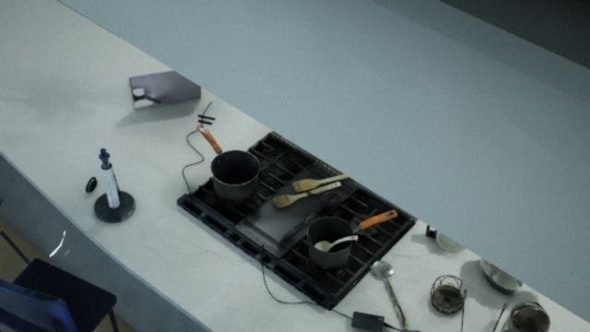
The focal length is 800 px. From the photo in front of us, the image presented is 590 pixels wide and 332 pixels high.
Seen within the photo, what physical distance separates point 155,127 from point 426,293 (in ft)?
4.571

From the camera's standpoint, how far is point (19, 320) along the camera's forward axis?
3.087m

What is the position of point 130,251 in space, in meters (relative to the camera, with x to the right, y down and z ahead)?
(-0.622, 0.322, 3.020)

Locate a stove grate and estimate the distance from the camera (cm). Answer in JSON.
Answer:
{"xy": [352, 274], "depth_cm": 292.6}

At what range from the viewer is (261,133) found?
137.58 inches

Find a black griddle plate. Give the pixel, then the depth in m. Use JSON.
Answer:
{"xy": [276, 219], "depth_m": 3.110}

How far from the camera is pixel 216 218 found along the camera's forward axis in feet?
10.204

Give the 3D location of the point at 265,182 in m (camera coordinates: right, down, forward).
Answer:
(-0.120, 0.067, 3.308)

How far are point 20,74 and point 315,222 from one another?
1.695 meters

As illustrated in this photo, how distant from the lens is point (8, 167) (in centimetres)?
374.0

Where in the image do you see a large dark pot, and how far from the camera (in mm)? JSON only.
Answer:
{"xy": [236, 187], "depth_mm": 3071}

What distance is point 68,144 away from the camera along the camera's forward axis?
11.217ft

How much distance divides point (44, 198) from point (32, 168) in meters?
0.373

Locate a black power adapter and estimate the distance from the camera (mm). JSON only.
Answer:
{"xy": [358, 320], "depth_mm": 2787}

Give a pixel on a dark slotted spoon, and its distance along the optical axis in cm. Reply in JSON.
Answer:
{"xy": [296, 229], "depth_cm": 305.0}

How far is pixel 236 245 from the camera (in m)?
3.036

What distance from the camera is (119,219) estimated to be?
3109mm

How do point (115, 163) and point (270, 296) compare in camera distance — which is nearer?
point (270, 296)

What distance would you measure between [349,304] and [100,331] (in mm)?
1509

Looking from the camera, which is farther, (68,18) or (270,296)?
(68,18)

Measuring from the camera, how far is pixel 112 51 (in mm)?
3881

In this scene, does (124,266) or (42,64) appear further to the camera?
(42,64)
